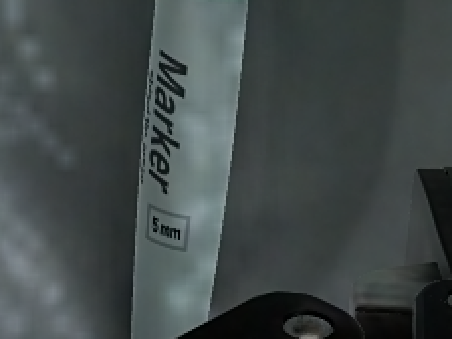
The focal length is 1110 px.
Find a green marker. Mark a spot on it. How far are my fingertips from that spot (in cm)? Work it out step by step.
Where the fingertips would meet: at (449, 236), depth ≈ 16.8 cm
Green marker: at (179, 113), depth ≈ 22.5 cm
Ahead = object depth - fingertip depth = 22.5 - 16.8 = 5.7 cm
Right of the fingertips ≈ -4.6 cm
Down from the fingertips ≈ -1.5 cm
Straight-line distance = √(ahead² + right² + down²) = √(5.7² + (-4.6)² + (-1.5)²) = 7.5 cm
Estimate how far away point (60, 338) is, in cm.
25.2
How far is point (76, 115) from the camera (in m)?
0.267
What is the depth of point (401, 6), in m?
0.243
